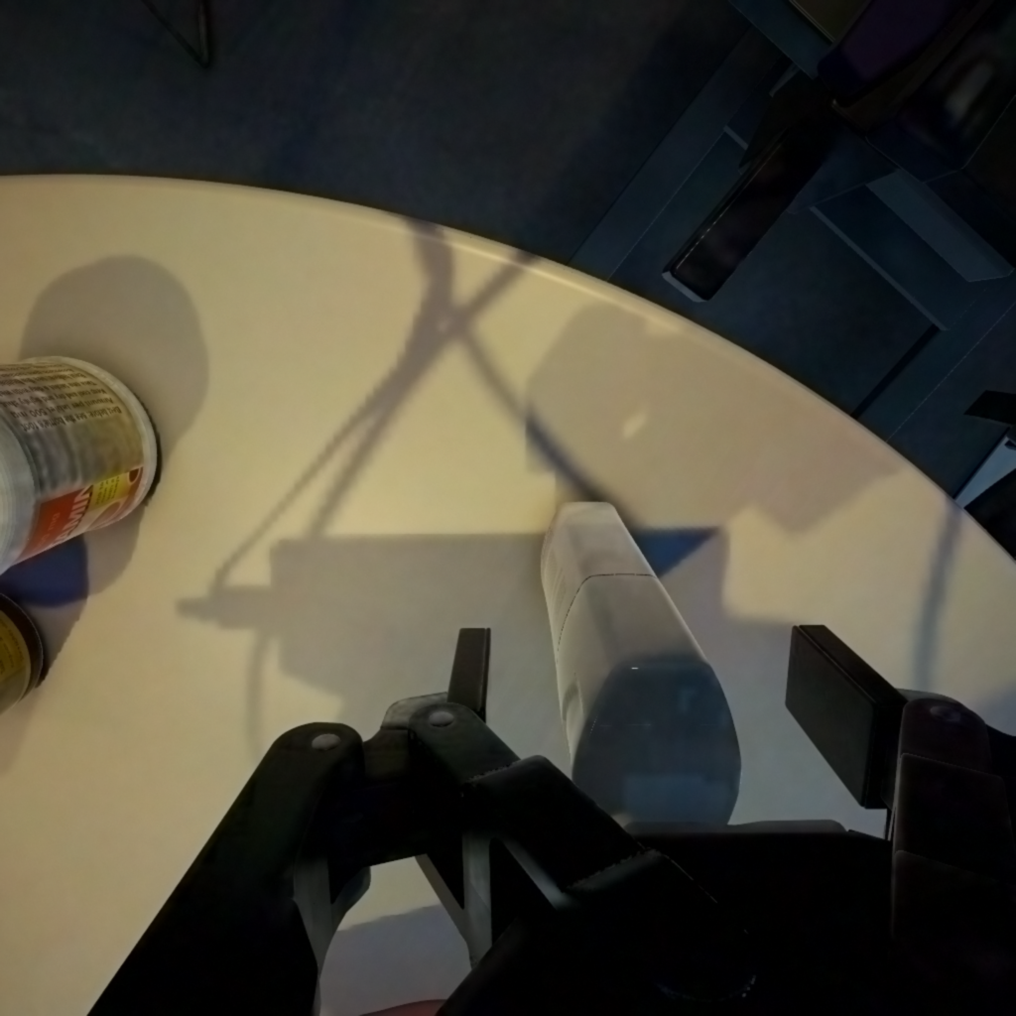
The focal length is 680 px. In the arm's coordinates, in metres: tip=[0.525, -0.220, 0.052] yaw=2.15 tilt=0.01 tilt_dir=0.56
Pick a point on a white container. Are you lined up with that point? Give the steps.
White container: at (597, 528)
Going straight down, the gripper lands at: (599, 560)
Error right in the picture ≈ -0.006 m
Error up in the picture ≈ 0.022 m
Picture right, in the arm's axes = (cos(yaw), sin(yaw)) = (cos(2.15), sin(2.15)) = (-0.547, 0.837)
Picture up, in the arm's axes = (-sin(yaw), cos(yaw)) = (-0.837, -0.547)
Move = error right × picture right + error up × picture up = -0.006 × (-0.547, 0.837) + 0.022 × (-0.837, -0.547) = (-0.015, -0.017) m
Target = tip + move = (0.525, -0.220) + (-0.015, -0.017) = (0.510, -0.237) m
Length of the move = √((-0.015)² + (-0.017)²) = 0.023 m
Lined up (within 0.02 m)? 0.023 ≥ 0.02, so no
